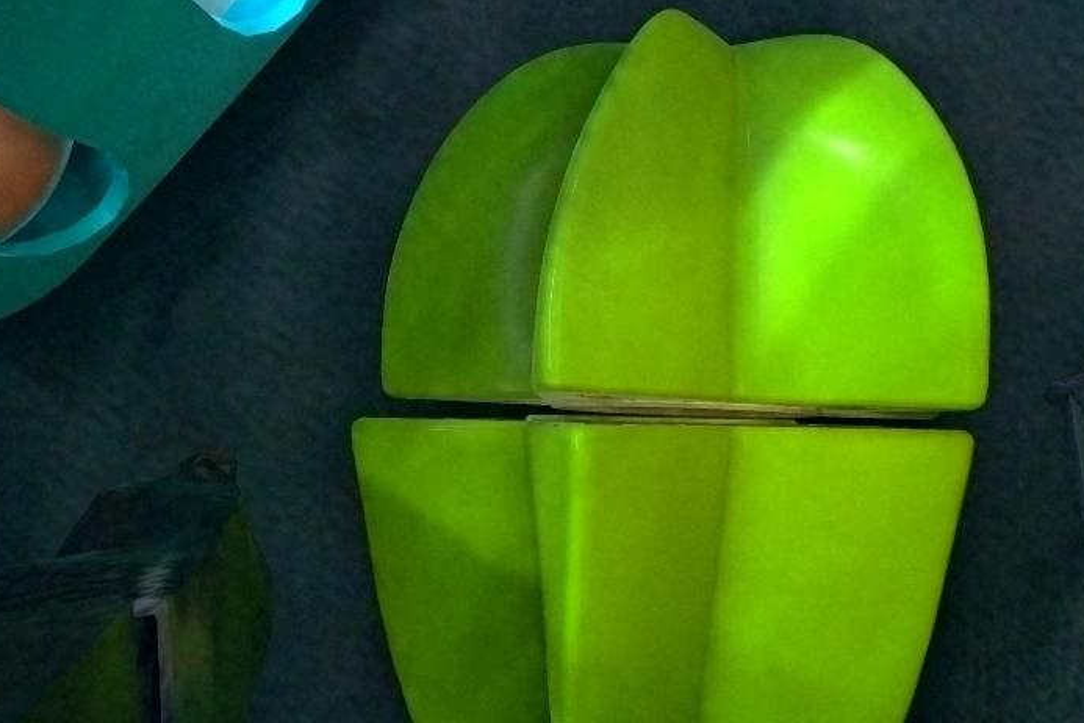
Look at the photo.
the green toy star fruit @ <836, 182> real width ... 1.2 in
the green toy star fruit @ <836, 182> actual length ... 1.9 in
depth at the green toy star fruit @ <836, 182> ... 5.7 in
